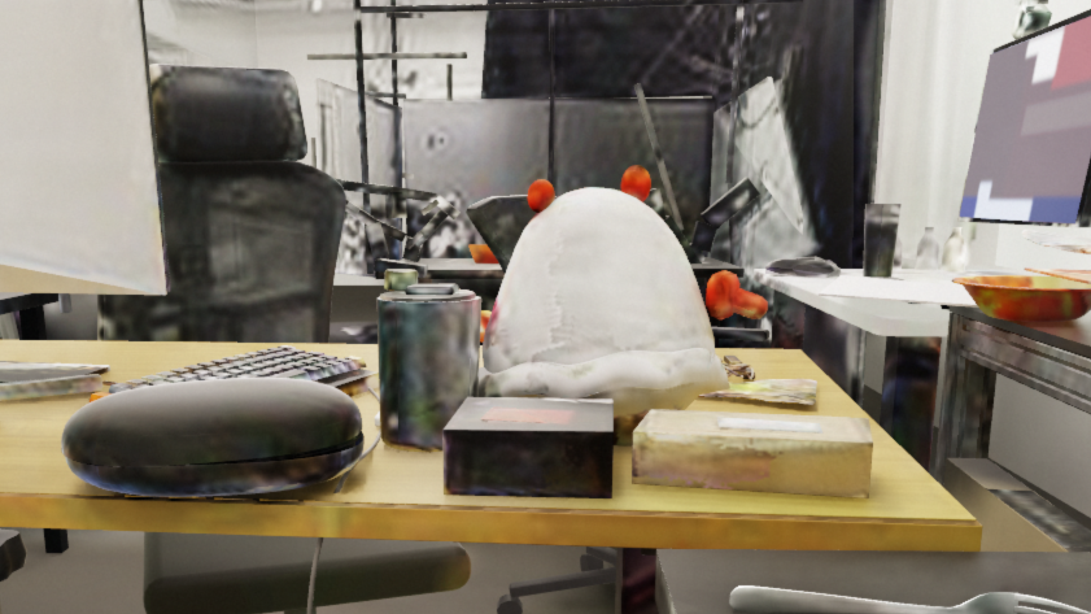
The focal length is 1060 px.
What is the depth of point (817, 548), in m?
0.68
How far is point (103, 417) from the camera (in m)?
0.69
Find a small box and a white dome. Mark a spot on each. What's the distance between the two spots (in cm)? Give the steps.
Small box: pixel (667, 461), depth ≈ 74.0 cm
White dome: pixel (576, 329), depth ≈ 81.9 cm
Difference in the image plane ≈ 11.7 cm
Depth difference = 81.9 - 74.0 = 7.9 cm
Total distance = sqrt(difference in the image plane^2 + depth difference^2) = sqrt(11.7^2 + 7.9^2) = 14.1 cm
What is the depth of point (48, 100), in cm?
89.0
